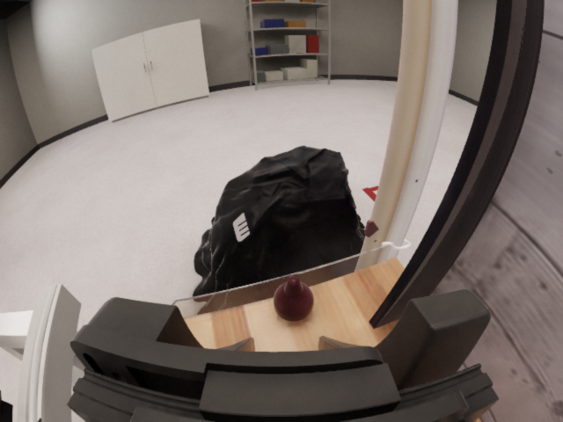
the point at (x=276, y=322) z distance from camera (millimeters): 176
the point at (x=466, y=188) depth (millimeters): 76
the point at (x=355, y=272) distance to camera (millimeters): 207
